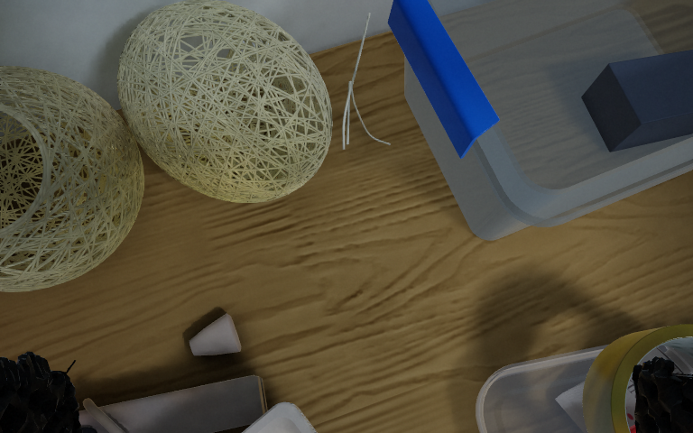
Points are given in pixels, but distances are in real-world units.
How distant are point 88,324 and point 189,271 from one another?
0.07 metres

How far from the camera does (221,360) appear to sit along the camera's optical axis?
1.256 feet

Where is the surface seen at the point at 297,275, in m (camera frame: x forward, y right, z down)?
(0.401, -0.034, 0.040)

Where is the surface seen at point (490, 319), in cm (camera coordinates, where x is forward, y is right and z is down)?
(39.5, 9.7, 6.9)

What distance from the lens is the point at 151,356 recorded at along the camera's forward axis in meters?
0.38

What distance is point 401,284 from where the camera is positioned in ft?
1.31

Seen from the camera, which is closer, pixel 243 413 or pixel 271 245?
pixel 243 413

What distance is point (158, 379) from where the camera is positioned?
37.8 centimetres

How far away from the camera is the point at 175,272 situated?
0.40 metres

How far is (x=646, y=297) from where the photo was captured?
40.2 centimetres

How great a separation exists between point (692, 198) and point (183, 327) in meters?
0.37

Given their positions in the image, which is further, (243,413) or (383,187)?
(383,187)

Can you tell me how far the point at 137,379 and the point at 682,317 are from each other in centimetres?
36.4

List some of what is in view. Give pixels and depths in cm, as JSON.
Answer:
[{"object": "yellow tape roll", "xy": [603, 377], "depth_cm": 31.3}, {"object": "cream woven yarn ball", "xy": [180, 11], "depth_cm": 31.6}, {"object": "slate-blue box", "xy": [651, 87], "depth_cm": 39.4}]

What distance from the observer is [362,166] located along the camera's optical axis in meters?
0.43

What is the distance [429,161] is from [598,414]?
0.656 ft

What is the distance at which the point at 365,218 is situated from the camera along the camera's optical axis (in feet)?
1.36

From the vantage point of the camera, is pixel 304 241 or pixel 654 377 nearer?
pixel 654 377
